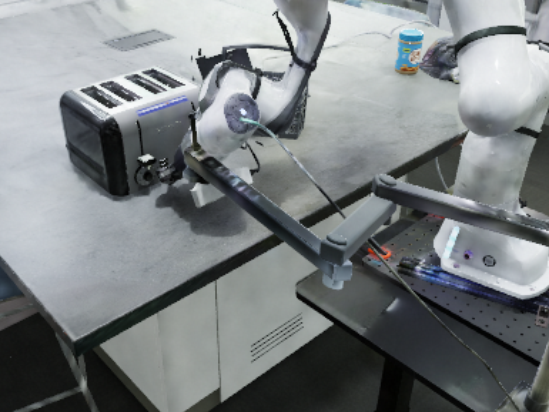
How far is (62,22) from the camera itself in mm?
2372

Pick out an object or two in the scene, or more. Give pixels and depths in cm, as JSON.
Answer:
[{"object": "blue lid jar", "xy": [412, 50], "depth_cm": 188.7}]

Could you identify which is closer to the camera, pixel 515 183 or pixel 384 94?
pixel 515 183

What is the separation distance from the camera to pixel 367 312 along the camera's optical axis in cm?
111.6

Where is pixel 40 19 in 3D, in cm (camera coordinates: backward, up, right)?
(-240.2, 75.1, -94.0)

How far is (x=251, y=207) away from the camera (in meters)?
0.713

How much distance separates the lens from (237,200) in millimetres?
732

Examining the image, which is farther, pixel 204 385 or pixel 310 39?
pixel 204 385

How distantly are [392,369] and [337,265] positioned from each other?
2.944ft

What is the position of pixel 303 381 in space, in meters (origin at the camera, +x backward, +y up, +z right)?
(-2.119, -0.611, 0.099)

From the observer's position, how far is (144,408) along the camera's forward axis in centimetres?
200.0

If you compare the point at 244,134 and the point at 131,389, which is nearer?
the point at 244,134

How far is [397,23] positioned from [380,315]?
1.596 meters

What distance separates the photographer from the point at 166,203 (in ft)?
4.255

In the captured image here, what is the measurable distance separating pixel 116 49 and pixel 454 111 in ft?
3.810

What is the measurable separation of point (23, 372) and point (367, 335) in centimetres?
152.5

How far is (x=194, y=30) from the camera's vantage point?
229.2 centimetres

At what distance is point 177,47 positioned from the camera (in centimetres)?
213.0
